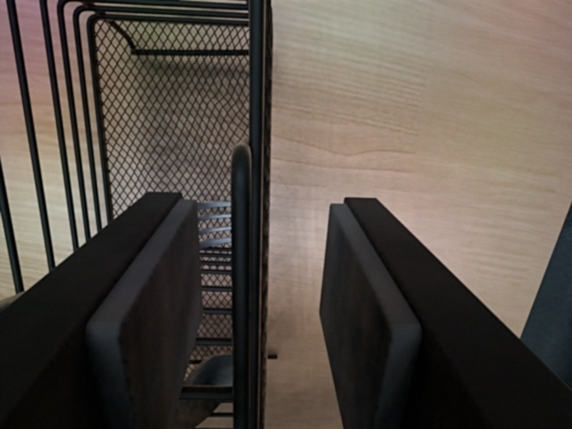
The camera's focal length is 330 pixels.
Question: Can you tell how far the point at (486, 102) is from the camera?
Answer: 0.190 meters

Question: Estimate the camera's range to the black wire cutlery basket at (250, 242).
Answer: 0.047 meters

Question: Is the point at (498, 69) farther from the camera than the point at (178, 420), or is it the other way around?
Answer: the point at (498, 69)

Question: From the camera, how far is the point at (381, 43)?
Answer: 0.180 meters

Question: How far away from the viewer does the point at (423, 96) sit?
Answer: 0.188 meters

